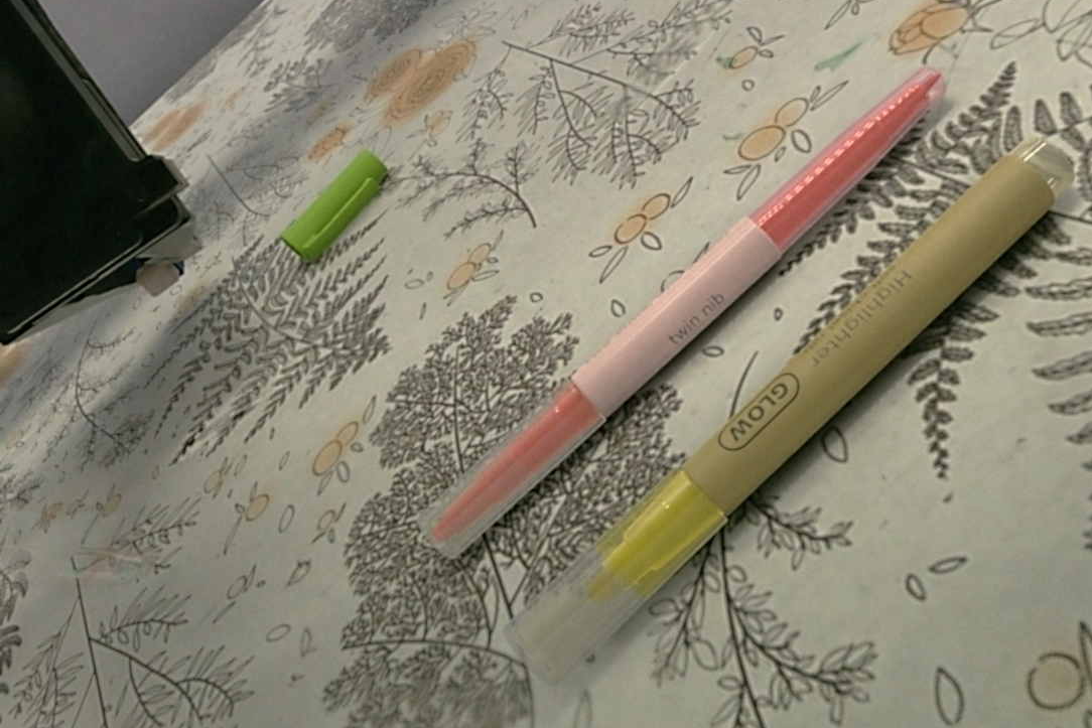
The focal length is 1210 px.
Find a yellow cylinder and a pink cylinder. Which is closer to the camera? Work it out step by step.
Yellow cylinder: at (631, 554), depth: about 19.4 cm
Pink cylinder: at (529, 452), depth: about 23.5 cm
Depths: 19.4 < 23.5
Closer to the camera: yellow cylinder
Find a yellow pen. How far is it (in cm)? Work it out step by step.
Pixel: (845, 354)
Endpoints: (701, 492), (1059, 150)
Apparent span = sqrt((1059 - 701)^2 + (492 - 150)^2) = 495 px
Real span: about 8.1 cm
Depth = focal length * real span / apparent span = 1210 * 8.1 / 495 = 19.8 cm
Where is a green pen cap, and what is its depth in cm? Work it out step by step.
Pixel: (327, 215)
Endpoints: (294, 252), (380, 161)
Apparent span = sqrt((380 - 294)^2 + (252 - 161)^2) = 125 px
Real span: about 4.3 cm
Depth = focal length * real span / apparent span = 1210 * 4.3 / 125 = 41.6 cm
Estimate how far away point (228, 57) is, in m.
0.72
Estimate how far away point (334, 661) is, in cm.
24.5
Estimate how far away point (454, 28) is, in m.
0.48
